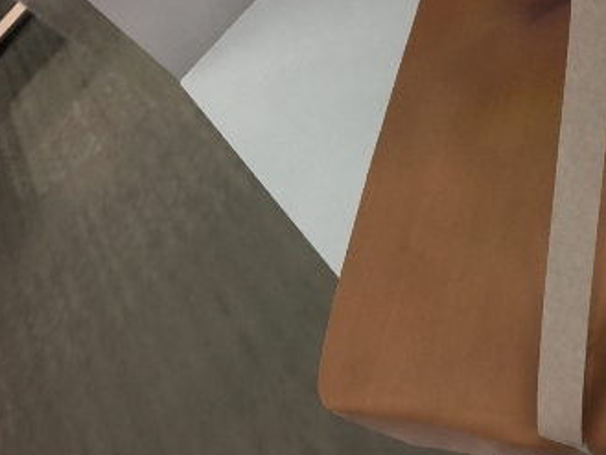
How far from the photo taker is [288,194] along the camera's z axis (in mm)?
493

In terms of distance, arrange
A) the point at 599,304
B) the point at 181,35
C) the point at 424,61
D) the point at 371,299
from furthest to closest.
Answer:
1. the point at 181,35
2. the point at 424,61
3. the point at 371,299
4. the point at 599,304

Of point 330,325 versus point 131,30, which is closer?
point 330,325

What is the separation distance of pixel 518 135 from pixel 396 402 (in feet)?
0.332

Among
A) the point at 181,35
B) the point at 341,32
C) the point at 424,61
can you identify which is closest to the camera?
the point at 424,61

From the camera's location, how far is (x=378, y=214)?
236mm

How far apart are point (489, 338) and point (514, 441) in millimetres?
31

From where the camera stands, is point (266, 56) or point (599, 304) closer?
point (599, 304)

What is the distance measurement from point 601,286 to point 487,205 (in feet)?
0.156

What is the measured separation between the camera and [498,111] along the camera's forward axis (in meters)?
0.221

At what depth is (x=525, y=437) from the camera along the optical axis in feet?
0.547

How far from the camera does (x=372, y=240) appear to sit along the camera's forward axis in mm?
231

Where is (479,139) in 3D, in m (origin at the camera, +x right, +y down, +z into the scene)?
(0.065, -0.032, 0.221)

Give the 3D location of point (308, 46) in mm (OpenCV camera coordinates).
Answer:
(6, -165, 566)

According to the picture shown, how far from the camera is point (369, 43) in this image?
20.47 inches

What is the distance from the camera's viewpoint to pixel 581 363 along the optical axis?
15.1 cm

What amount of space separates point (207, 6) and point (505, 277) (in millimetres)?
533

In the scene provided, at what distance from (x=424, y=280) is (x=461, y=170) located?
44mm

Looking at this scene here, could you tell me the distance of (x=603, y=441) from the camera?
6.00 inches

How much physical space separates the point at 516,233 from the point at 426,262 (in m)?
0.033

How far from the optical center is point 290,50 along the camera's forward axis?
58.0 cm

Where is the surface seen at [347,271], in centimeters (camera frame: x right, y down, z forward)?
(1.7, 1.7, 23.2)
